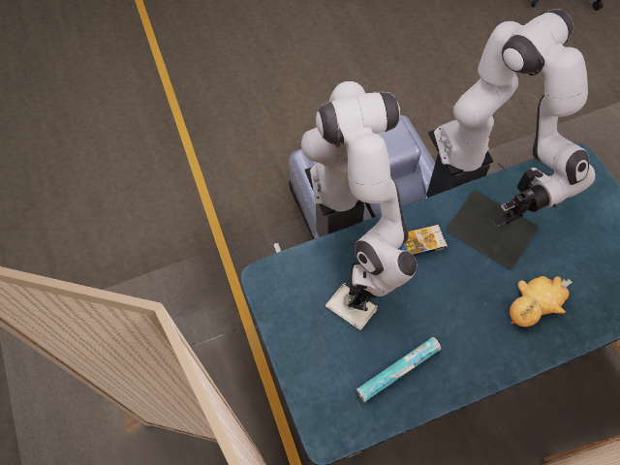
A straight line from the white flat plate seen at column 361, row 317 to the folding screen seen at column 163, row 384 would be 0.69 m long.
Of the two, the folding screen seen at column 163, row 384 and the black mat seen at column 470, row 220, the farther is the black mat.
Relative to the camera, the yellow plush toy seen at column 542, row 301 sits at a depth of 1.92 m.
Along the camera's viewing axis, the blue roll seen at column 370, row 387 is 1.85 m out.
